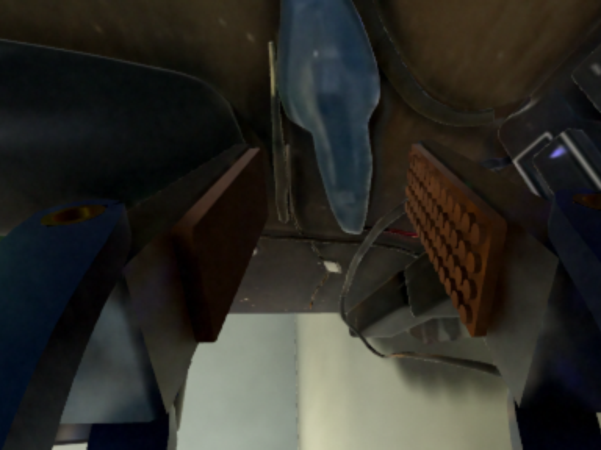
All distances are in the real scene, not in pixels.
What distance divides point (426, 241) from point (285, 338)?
57.77 inches

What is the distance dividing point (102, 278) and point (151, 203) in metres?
0.03

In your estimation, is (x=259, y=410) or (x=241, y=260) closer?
(x=241, y=260)

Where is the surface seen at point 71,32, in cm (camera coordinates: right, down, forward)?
(-5.6, -4.8, 9.4)

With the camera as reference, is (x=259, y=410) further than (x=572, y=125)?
Yes

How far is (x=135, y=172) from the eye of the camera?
0.10 meters

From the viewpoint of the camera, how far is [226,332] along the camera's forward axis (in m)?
1.44

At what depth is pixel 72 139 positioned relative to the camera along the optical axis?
0.283 ft

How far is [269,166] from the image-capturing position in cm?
14.4

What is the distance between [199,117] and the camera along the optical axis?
97 millimetres

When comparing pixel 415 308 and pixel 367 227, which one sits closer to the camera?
pixel 367 227

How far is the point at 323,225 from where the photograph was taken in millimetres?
192

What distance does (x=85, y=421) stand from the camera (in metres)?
0.05

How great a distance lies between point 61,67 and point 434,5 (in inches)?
3.58

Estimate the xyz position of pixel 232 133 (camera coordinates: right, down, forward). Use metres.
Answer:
(-0.019, -0.026, 0.104)

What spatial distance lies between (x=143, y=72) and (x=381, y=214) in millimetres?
125

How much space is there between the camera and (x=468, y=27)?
9.1 cm
